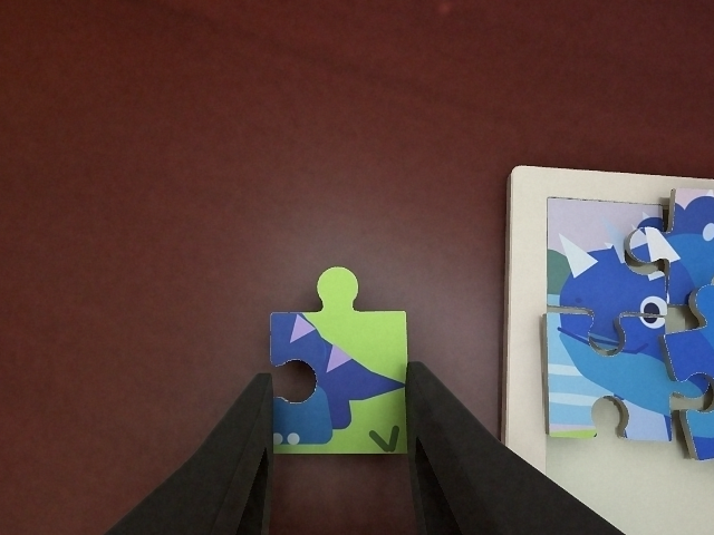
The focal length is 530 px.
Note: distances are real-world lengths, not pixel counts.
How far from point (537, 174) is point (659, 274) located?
1.57 inches

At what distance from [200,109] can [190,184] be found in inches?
0.96

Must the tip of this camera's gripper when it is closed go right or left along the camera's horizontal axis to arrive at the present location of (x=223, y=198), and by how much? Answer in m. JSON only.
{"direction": "left", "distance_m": 0.035}

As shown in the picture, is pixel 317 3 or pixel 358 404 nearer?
pixel 358 404

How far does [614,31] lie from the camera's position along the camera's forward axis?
0.165 metres

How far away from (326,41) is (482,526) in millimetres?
145

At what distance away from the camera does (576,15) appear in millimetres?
167

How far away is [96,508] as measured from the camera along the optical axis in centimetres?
13.1

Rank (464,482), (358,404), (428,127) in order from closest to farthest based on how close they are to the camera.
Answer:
(464,482), (358,404), (428,127)

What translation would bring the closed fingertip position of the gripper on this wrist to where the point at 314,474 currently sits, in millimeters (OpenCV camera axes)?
(-7, 26, 21)

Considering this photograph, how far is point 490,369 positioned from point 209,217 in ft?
0.287

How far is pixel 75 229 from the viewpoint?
150 mm

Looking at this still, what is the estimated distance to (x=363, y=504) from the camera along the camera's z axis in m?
0.132

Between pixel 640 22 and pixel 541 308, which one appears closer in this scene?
pixel 541 308

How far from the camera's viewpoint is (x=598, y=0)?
0.551 feet

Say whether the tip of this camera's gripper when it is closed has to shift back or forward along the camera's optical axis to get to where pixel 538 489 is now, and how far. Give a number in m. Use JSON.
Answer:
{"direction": "back", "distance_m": 0.048}

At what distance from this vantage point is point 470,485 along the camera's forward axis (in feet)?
0.217

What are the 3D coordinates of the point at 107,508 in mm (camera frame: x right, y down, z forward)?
(-63, 61, 131)

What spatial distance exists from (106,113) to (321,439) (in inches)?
4.66

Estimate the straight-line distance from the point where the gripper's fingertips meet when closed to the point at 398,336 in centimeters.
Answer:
1.7

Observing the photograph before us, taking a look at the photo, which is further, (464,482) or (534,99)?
(534,99)

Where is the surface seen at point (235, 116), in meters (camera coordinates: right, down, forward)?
(-0.037, -0.045, 0.159)

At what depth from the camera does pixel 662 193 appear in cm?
14.6

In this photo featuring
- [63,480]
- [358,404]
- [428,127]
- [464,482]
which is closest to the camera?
[464,482]

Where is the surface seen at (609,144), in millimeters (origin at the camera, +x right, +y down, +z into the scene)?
(72, -35, 156)

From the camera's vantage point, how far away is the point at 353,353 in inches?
4.47

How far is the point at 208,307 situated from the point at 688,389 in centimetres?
12.2
